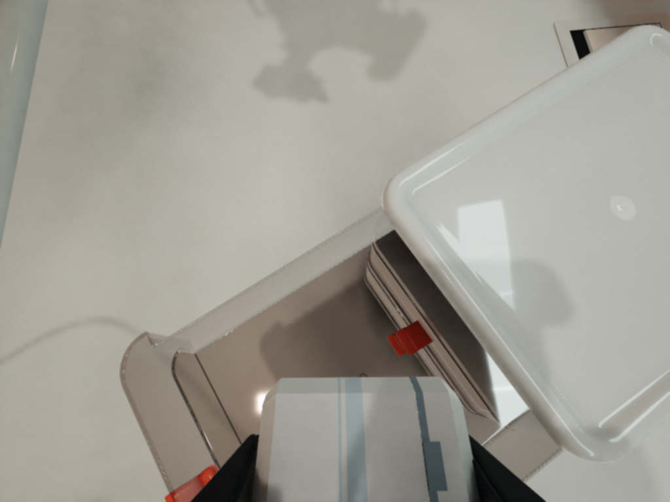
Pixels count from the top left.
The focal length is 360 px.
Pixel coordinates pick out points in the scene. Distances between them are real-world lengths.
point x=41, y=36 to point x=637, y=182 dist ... 0.539 metres
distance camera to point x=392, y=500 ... 0.081 metres
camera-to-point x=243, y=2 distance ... 0.390 metres
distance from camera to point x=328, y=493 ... 0.082 metres
